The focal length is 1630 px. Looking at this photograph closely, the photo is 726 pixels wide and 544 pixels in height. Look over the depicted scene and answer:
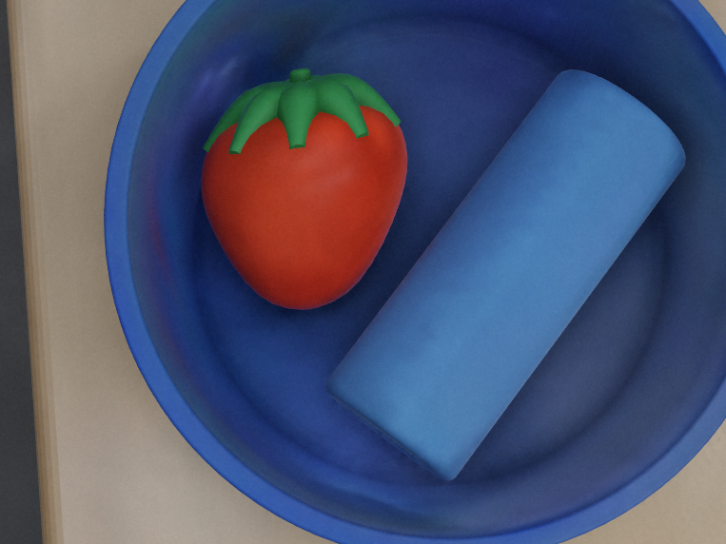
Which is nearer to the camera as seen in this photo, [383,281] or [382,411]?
[382,411]

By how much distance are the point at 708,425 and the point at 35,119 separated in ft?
0.531

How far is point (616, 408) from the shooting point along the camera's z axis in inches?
12.71

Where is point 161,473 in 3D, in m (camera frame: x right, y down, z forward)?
(-0.043, 0.043, 0.349)

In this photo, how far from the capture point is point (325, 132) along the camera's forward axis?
295 millimetres

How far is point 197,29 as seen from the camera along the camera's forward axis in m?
0.293

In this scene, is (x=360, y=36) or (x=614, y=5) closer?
(x=614, y=5)

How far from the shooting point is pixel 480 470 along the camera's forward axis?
0.327 m

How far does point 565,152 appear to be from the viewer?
0.979 feet

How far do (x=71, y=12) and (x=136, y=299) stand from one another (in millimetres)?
101

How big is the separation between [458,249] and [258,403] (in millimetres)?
56

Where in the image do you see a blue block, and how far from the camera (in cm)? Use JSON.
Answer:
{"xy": [416, 392], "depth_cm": 29.2}

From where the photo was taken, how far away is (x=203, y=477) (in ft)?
1.147

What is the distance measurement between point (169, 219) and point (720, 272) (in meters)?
0.105

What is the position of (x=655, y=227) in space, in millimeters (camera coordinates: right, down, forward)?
(60, -9, 334)

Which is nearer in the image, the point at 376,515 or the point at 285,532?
the point at 376,515

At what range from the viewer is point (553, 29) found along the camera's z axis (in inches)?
12.91

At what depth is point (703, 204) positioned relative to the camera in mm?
314

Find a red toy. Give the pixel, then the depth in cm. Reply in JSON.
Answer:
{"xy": [307, 188], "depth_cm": 29.4}
